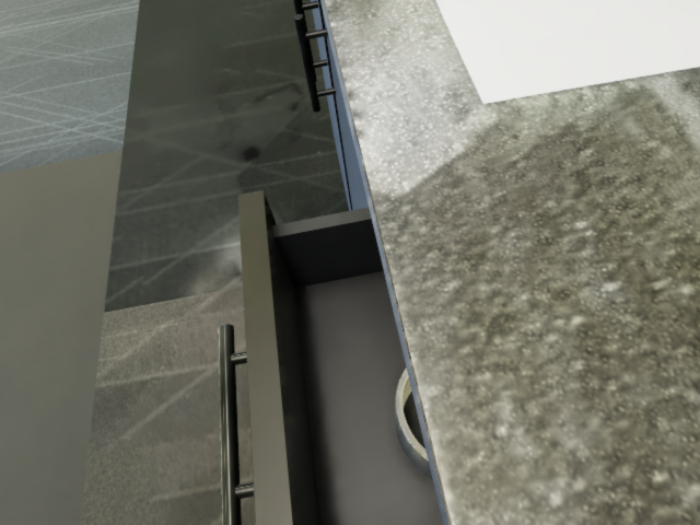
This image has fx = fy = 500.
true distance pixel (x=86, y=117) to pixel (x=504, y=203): 1808 millimetres
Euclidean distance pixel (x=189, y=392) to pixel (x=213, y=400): 65 millimetres
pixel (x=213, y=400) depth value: 1153 millimetres
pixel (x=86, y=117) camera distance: 1732 millimetres
